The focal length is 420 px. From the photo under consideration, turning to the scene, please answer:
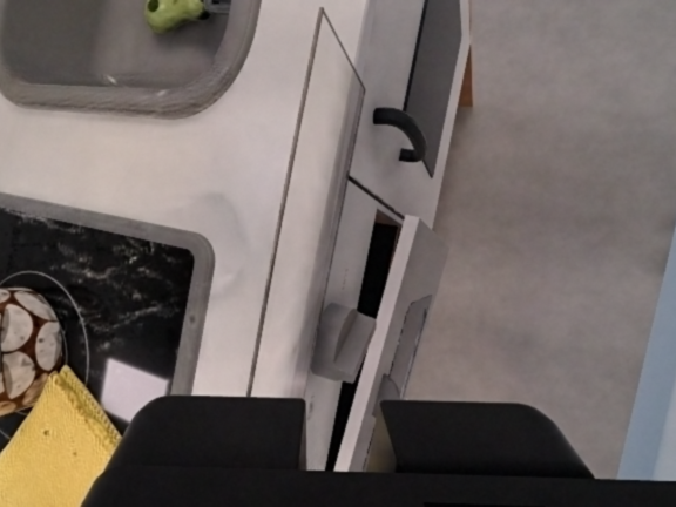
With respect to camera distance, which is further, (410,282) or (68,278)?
(410,282)

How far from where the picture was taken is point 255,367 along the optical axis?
0.127 metres

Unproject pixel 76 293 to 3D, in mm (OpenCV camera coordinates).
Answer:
(-132, 20, 202)

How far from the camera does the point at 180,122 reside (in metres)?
0.193

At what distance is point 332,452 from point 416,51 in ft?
1.173

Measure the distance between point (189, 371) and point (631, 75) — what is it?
854mm

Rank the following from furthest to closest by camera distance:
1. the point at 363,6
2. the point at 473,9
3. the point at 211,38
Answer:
the point at 473,9 > the point at 211,38 > the point at 363,6

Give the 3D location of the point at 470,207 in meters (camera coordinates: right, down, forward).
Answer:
(0.239, -0.085, 0.809)

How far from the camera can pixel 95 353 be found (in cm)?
19.7

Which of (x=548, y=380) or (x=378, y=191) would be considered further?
(x=548, y=380)

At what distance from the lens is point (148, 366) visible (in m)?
0.187

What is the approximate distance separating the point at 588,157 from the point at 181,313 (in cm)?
77.6

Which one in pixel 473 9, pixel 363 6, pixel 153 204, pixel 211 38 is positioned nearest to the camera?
pixel 363 6

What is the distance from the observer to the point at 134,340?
19.0 centimetres

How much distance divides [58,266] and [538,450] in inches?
9.12

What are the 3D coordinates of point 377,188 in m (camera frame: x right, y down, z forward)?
(0.024, -0.041, 0.272)

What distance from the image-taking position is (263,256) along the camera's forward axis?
17.6cm

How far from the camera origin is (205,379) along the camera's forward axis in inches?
7.17

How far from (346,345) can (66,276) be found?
5.82 inches

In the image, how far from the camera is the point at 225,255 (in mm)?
182

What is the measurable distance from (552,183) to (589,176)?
2.17 inches

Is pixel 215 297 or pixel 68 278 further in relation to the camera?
pixel 68 278

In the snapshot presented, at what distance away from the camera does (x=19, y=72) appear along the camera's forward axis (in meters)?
0.235
